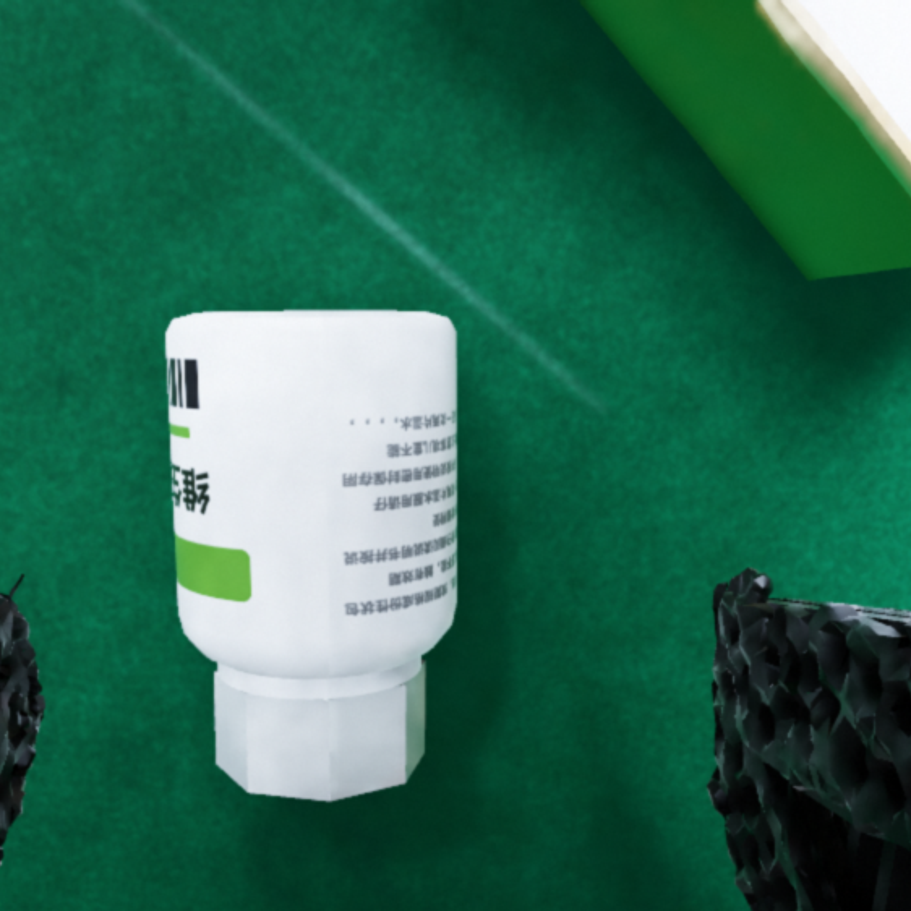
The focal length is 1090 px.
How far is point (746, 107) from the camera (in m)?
0.119
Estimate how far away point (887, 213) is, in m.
0.109
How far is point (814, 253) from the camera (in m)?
0.134
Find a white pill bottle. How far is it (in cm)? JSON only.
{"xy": [287, 462], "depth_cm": 11.3}
